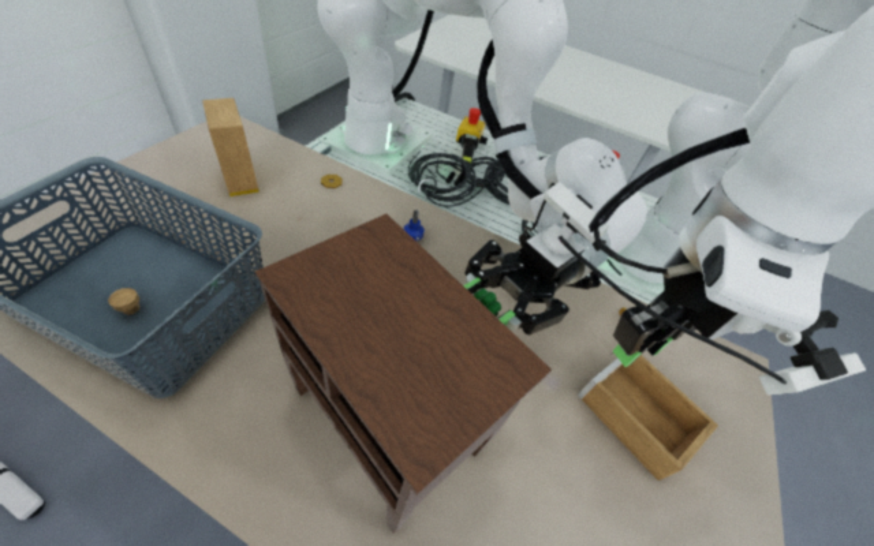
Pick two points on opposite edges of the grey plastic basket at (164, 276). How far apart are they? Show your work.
True size ≈ 24.0 cm
Endpoints: (75, 353), (168, 185)
Size in the image = √((168 − 75)² + (353 − 185)²) = 192 px
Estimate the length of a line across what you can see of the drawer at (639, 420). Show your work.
True size ≈ 10.8 cm
Endpoints: (620, 440), (675, 386)
Size in the image = √((675 − 620)² + (440 − 386)²) = 77 px
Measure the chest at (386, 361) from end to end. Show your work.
True size ≈ 25.5 cm
Endpoints: (287, 256), (476, 455)
Size in the image = √((476 − 287)² + (455 − 256)²) = 274 px
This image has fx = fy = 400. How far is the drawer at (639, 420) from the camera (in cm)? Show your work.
Distance from the camera = focal length × true size ÷ size in the image = 400 × 10.8 ÷ 77 = 56.1 cm
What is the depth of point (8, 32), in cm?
132.0
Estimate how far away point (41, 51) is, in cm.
141.2
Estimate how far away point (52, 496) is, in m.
1.147
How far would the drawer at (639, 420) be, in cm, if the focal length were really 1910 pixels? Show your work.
Distance from the camera = focal length × true size ÷ size in the image = 1910 × 10.8 ÷ 77 = 267.9 cm
